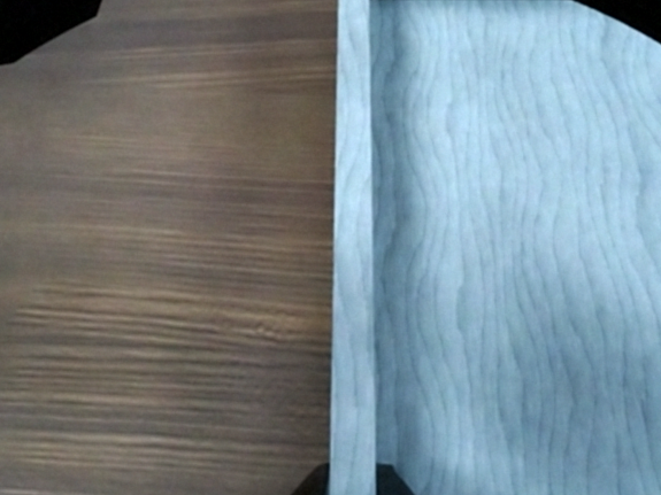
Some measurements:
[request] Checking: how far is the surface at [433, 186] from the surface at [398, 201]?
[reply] 1.3 cm.
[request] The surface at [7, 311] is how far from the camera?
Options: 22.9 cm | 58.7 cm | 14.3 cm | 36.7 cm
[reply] 14.3 cm
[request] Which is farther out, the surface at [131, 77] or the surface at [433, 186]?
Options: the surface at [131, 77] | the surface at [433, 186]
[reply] the surface at [131, 77]
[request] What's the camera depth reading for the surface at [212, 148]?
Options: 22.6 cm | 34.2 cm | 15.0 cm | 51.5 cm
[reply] 15.0 cm
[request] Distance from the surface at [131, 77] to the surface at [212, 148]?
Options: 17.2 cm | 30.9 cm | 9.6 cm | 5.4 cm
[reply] 5.4 cm
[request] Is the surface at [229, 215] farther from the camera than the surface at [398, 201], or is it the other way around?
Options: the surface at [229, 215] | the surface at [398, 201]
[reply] the surface at [229, 215]
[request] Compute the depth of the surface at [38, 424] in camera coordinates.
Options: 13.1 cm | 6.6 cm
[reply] 13.1 cm
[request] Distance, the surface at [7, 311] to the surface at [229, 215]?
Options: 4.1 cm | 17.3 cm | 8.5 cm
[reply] 8.5 cm
